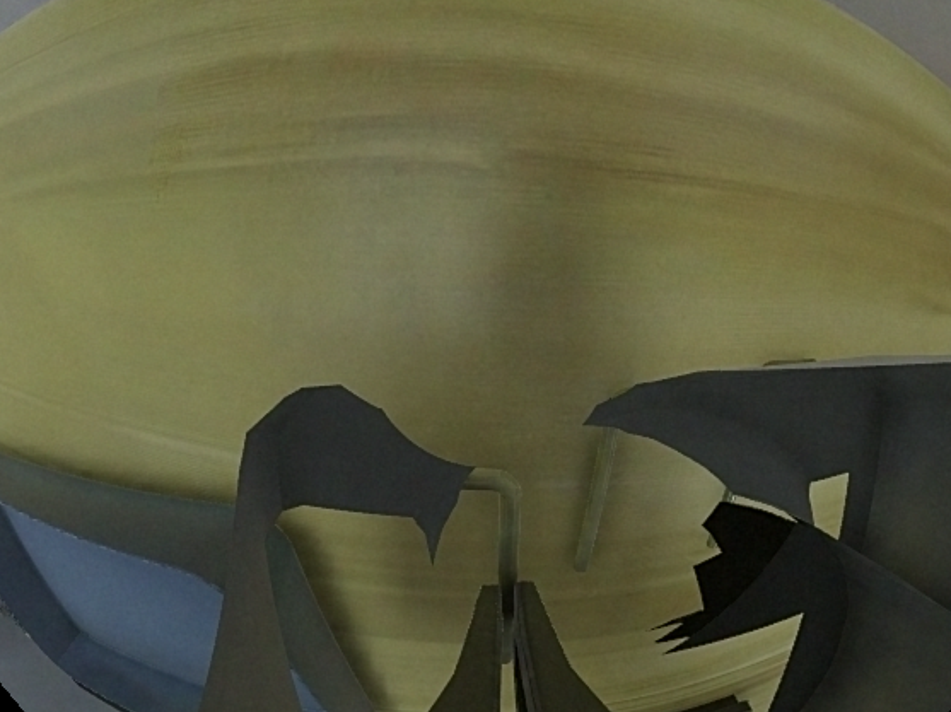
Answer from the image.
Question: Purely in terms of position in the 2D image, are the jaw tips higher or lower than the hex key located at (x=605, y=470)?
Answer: lower

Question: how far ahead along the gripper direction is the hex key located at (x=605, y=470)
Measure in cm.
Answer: about 2.9 cm

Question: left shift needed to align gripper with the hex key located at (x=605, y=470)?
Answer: no

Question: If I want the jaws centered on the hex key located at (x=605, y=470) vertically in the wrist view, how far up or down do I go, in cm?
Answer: up: 1.9 cm

